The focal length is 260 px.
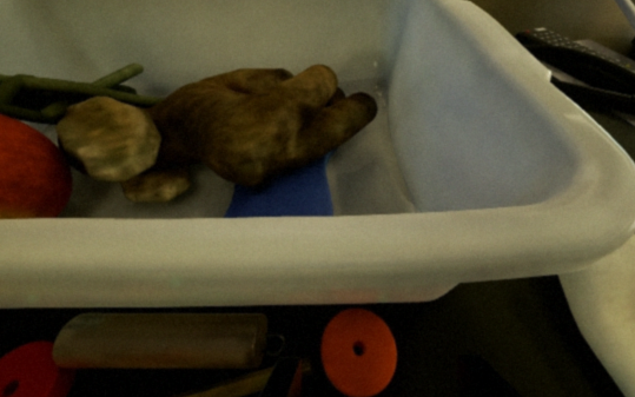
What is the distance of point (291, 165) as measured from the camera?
0.168 m

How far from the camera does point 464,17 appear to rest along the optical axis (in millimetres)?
133

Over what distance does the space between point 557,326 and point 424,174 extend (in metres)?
0.104

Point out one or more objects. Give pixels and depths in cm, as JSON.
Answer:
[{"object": "orange disc", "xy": [378, 343], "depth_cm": 12.1}, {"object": "brown plush toy", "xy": [292, 117], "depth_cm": 15.1}, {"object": "cylindrical tube", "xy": [198, 346], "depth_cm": 11.9}]

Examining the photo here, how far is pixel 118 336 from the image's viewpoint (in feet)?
0.403

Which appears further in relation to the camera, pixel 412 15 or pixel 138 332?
pixel 412 15

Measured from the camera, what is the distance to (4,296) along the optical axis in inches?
4.84

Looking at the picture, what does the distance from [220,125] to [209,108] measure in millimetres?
20

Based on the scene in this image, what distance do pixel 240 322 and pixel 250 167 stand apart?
2.87 inches

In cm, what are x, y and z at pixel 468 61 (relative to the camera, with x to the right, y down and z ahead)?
(7.3, -6.6, 11.9)

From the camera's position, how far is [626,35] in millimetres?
360

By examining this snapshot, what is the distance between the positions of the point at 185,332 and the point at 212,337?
0.040 ft

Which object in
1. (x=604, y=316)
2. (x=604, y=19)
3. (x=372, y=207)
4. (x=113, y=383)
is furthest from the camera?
(x=604, y=19)

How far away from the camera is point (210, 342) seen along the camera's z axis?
11.9 cm

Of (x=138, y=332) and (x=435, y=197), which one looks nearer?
(x=138, y=332)

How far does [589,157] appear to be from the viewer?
0.201 ft

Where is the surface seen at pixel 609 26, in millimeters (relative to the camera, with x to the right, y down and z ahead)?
(488, -288, 387)

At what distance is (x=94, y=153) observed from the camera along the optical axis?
15.1 centimetres
